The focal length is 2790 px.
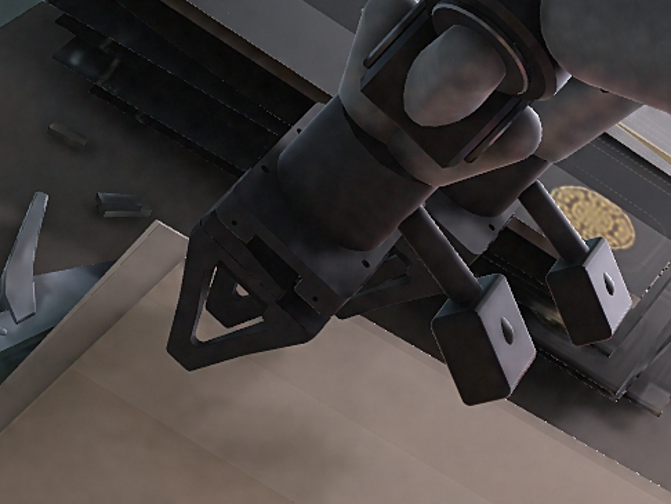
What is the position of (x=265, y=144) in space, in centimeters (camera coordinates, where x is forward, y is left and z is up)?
(160.9, 4.0, 6.2)

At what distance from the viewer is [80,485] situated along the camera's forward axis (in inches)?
50.76

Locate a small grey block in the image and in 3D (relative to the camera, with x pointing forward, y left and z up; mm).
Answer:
[72, 138], at (1584, 149, 64)

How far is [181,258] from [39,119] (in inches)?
6.87

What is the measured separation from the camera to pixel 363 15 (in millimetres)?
1088

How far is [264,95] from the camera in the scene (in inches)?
62.24

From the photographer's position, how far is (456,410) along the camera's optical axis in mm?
1446

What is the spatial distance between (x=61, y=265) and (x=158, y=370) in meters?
0.138

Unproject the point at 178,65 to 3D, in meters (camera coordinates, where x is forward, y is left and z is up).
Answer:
(1.593, 0.089, 0.106)

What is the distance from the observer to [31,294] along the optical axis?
1426 mm

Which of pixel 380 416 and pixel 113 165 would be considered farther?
pixel 113 165

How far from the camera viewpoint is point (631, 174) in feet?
5.299

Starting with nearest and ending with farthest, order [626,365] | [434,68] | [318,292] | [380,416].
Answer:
[434,68], [318,292], [380,416], [626,365]

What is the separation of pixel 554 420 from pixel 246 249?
450 mm

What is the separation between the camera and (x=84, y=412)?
4.372ft

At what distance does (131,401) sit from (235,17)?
306mm

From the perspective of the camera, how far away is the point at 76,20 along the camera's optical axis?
1.640m
